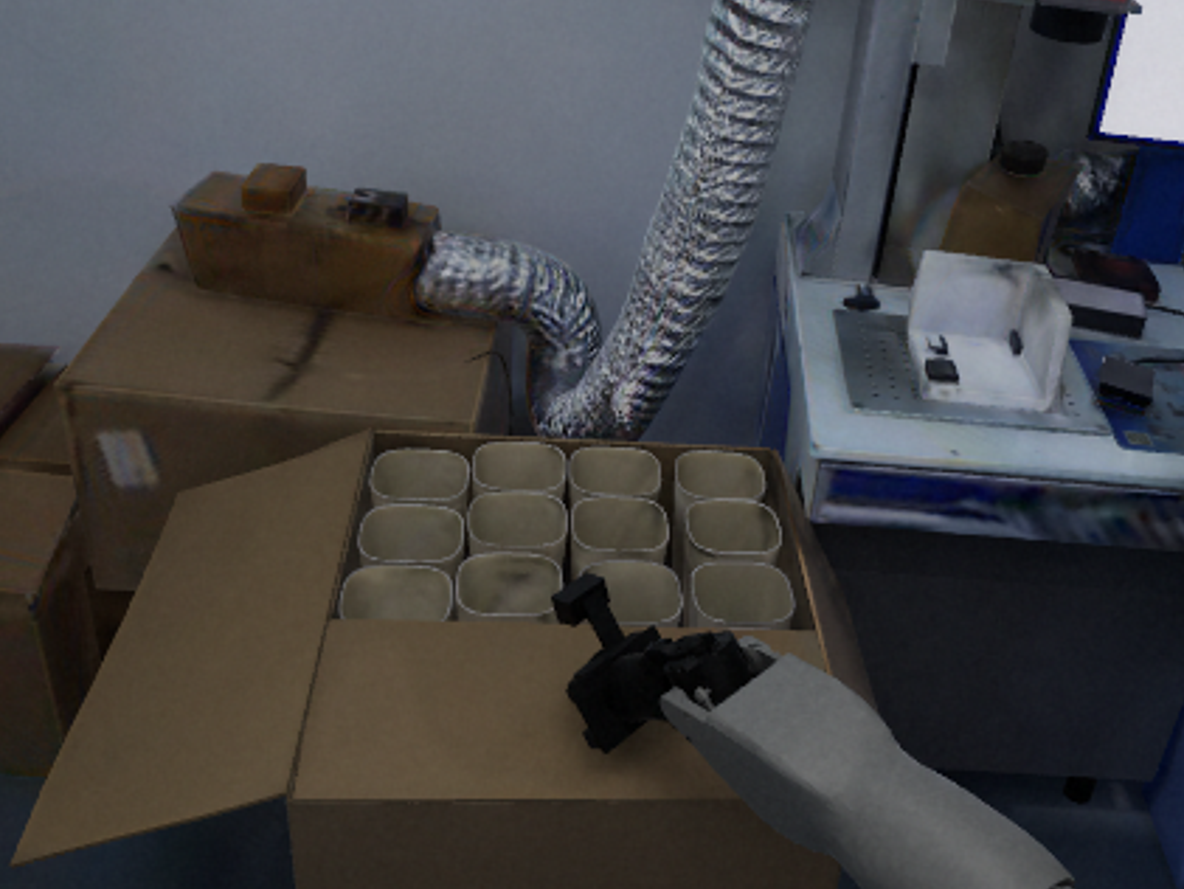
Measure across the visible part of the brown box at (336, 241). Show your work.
Physical size ≈ 33.8 cm
Edges: (174, 216), (426, 255)
Apparent size = √((426 - 174)² + (255 - 216)²) = 255 px
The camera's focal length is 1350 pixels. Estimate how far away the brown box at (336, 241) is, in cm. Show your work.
Distance = focal length · physical size / apparent size = 1350 · 33.8 / 255 = 178.9 cm
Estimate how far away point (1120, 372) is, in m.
1.684
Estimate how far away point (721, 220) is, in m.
1.637
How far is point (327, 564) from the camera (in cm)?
135.8
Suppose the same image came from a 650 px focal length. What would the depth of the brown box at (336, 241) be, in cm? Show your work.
Distance = focal length · physical size / apparent size = 650 · 33.8 / 255 = 86.2 cm
